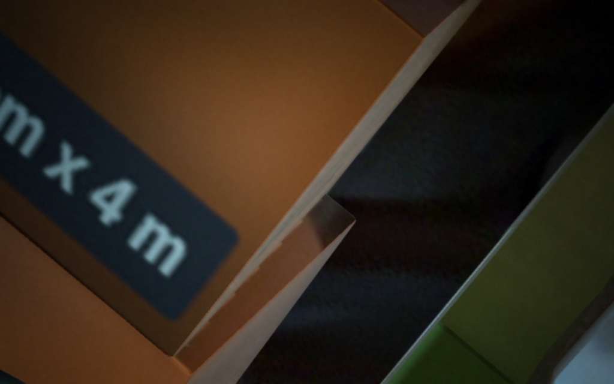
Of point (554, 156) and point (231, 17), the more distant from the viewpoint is point (554, 156).
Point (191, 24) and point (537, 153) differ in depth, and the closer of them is point (191, 24).
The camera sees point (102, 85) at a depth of 9.8 inches.
